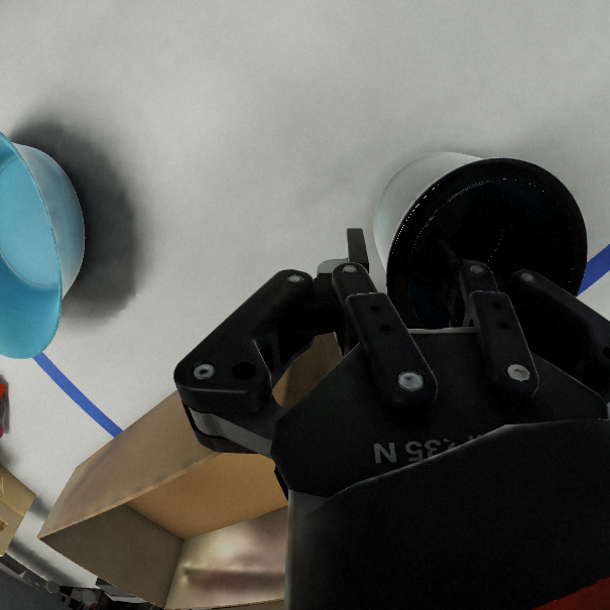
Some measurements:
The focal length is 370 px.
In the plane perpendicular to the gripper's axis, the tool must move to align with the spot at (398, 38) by 1.3 centimetres right and 10.5 centimetres up.
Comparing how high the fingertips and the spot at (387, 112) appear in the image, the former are lower.
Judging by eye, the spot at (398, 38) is 18.9 centimetres from the camera.
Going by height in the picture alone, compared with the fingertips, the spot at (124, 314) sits lower.
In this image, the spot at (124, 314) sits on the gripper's left.
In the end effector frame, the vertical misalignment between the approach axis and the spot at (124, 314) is 8.4 centimetres down.
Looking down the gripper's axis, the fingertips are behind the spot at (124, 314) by 6.2 centimetres.
